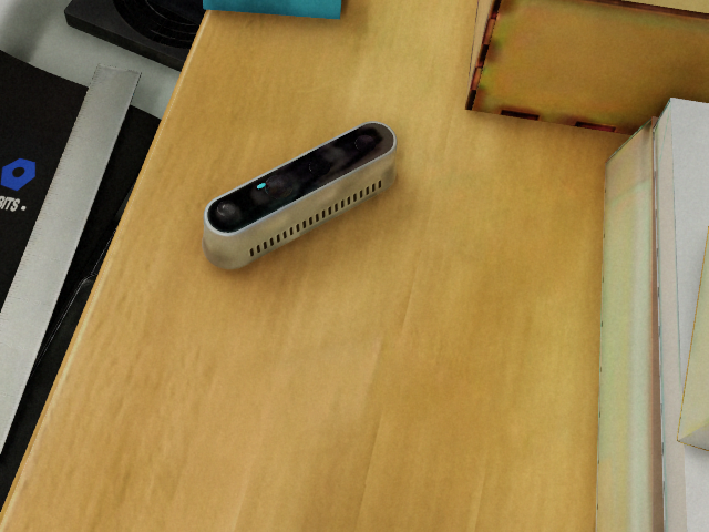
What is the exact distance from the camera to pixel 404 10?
0.49 m

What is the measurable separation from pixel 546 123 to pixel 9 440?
0.981 ft

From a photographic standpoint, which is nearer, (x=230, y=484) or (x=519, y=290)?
(x=230, y=484)

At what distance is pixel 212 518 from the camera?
0.37 meters

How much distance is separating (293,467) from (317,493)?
0.01 meters

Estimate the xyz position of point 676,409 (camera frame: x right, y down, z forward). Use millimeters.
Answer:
(108, 48, 350)

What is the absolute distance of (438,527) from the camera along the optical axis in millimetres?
377

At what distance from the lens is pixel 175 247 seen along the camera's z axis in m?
0.42

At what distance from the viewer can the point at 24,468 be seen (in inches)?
14.86

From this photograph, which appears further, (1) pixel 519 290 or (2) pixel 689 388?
(1) pixel 519 290

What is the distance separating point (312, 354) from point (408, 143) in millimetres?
109

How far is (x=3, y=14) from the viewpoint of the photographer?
0.67 metres

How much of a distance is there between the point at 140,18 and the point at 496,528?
1.407 feet

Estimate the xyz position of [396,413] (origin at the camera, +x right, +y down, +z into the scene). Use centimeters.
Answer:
(1.6, 5.6, 39.7)

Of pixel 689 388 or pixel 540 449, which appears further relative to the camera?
pixel 540 449

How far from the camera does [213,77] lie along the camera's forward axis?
46.7 centimetres

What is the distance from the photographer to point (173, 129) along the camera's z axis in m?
0.45

